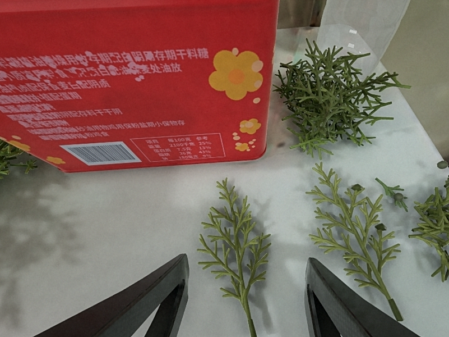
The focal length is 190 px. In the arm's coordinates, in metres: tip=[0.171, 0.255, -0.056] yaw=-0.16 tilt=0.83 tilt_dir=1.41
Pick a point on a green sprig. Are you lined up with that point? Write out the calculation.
Green sprig: pixel (441, 226)
Going straight down, the gripper lands at: (247, 269)
Gap right in the image ≈ 0.128 m
Gap up in the image ≈ 0.029 m
Image right, in the arm's axes = (cos(yaw), sin(yaw)) = (cos(-0.16), sin(-0.16)) = (0.987, -0.159)
Image up, in the arm's axes = (-sin(yaw), cos(yaw)) = (0.159, 0.987)
Move = gap right × image right + gap up × image up = 0.128 × (0.987, -0.159) + 0.029 × (0.159, 0.987) = (0.131, 0.008) m
New position = tip + move = (0.171, 0.255) + (0.131, 0.008) = (0.302, 0.263) m
Length of the move = √(0.131² + 0.008²) = 0.131 m
Lined up (within 0.02 m)? 0.131 ≥ 0.02, so no
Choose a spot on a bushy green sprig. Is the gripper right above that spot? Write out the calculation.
Bushy green sprig: pixel (327, 102)
Going straight down, the gripper lands at: (247, 269)
Gap right in the image ≈ 0.058 m
Gap up in the image ≈ 0.122 m
Image right, in the arm's axes = (cos(yaw), sin(yaw)) = (cos(-0.16), sin(-0.16)) = (0.987, -0.159)
Image up, in the arm's axes = (-sin(yaw), cos(yaw)) = (0.159, 0.987)
Move = gap right × image right + gap up × image up = 0.058 × (0.987, -0.159) + 0.122 × (0.159, 0.987) = (0.077, 0.111) m
New position = tip + move = (0.171, 0.255) + (0.077, 0.111) = (0.248, 0.366) m
Length of the move = √(0.077² + 0.111²) = 0.135 m
Lined up (within 0.02 m)? 0.135 ≥ 0.02, so no
